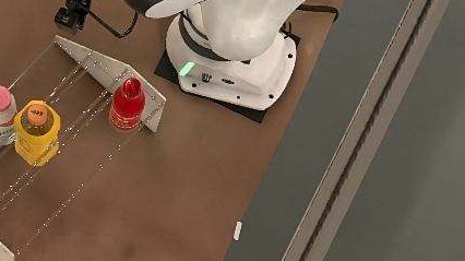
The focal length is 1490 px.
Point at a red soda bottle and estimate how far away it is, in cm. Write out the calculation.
Pixel: (122, 116)
Edges: (111, 105), (141, 113)
Size in the image = sqrt((141 - 111)^2 + (113 - 105)^2) = 31 px
Actual size ≈ 4.8 cm
Distance from the camera = focal length * actual size / size in the image = 1490 * 4.8 / 31 = 230.7 cm
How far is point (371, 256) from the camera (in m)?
3.252
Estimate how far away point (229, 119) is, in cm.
256.7
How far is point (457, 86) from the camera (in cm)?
334.0
